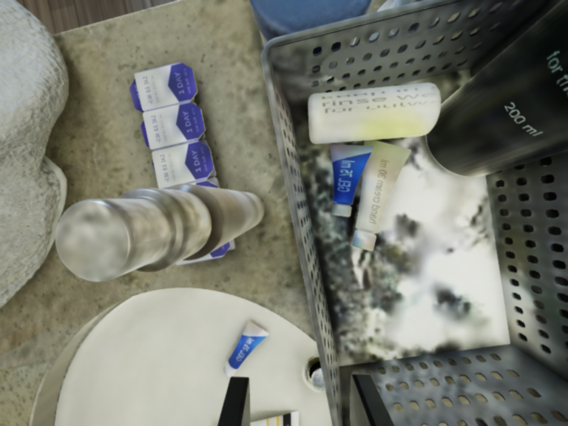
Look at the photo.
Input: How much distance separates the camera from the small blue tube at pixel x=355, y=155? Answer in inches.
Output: 6.0 inches.
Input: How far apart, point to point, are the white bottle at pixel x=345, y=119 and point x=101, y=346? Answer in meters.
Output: 0.339 meters.
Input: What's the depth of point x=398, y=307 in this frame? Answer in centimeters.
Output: 16.7 centimeters.
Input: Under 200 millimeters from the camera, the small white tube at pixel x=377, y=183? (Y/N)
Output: Y.
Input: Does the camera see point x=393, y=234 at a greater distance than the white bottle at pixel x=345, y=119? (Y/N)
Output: Y.
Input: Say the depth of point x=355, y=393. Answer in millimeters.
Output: 75 millimeters.
